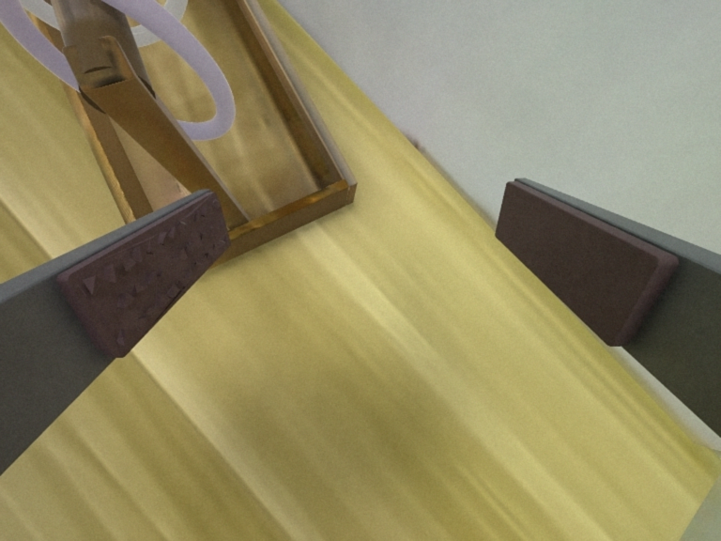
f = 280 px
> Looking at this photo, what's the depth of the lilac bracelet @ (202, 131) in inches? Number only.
5.2
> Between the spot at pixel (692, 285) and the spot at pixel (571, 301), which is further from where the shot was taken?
spot at pixel (571, 301)
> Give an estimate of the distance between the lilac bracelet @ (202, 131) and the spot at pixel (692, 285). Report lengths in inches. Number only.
6.6
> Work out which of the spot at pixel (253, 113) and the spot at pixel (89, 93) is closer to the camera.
spot at pixel (89, 93)
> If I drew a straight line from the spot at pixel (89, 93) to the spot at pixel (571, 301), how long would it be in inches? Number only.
5.2
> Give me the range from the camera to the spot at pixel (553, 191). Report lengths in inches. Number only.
3.0
